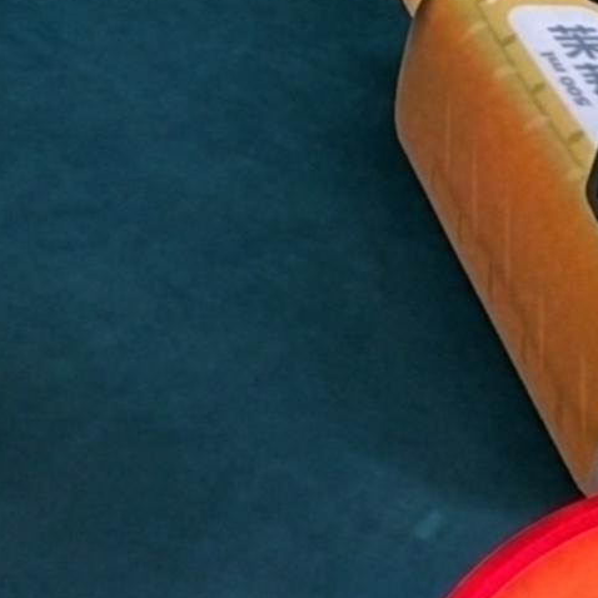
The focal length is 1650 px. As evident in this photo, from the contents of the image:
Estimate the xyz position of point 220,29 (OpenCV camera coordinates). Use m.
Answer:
(-0.024, -0.085, 0.518)

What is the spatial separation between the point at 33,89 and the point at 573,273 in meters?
0.183

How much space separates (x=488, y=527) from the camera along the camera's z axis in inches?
14.22

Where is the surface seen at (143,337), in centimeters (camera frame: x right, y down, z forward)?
(-3.7, 0.9, 39.3)

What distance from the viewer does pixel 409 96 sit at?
1.485 ft

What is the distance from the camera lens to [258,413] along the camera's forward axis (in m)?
0.378

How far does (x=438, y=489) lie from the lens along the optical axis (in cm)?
36.8

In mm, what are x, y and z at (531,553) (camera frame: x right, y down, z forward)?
(26, 28, 183)

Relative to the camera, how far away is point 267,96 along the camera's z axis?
1.607ft

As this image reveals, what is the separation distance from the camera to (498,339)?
0.415 metres

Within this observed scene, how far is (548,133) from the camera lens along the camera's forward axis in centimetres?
38.5

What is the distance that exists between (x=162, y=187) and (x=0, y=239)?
0.165 feet

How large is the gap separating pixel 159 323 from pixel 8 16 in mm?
147

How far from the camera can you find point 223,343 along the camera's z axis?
0.396 m

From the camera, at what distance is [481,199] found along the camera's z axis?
1.333 ft
